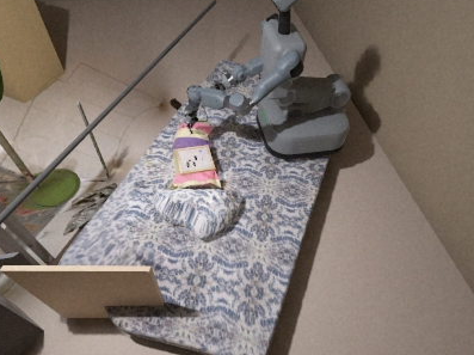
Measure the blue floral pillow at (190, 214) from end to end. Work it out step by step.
Actual span ~ 48.6 cm
Edge pixels: (158, 214), (237, 214)
Span in pixels = 237 - 158 = 79 px
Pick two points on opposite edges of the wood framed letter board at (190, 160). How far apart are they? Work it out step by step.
Actual span ~ 23.3 cm
Edge pixels: (178, 162), (212, 157)
Span in pixels = sqrt((212 - 178)**2 + (162 - 157)**2) = 34 px
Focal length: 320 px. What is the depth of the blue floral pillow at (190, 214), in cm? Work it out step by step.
Distance from the camera = focal length * actual span / span in pixels = 320 * 48.6 / 79 = 196.9 cm
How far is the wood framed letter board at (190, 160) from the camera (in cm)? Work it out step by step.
Distance from the camera = focal length * actual span / span in pixels = 320 * 23.3 / 34 = 219.3 cm
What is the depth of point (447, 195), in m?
2.17
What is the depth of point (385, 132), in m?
2.70
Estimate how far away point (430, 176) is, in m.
2.29
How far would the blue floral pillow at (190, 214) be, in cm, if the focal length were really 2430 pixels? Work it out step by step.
Distance from the camera = focal length * actual span / span in pixels = 2430 * 48.6 / 79 = 1494.9 cm
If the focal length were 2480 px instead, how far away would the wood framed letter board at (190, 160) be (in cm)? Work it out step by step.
Distance from the camera = focal length * actual span / span in pixels = 2480 * 23.3 / 34 = 1699.5 cm
